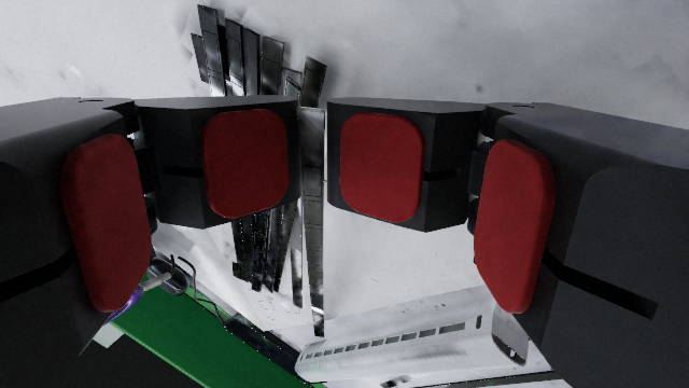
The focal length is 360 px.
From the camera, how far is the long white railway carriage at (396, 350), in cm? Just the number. 29.6
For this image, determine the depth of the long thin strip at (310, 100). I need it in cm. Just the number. 17.1
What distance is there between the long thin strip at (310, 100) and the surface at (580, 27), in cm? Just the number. 10.9
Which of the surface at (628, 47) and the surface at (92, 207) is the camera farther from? surface at (628, 47)
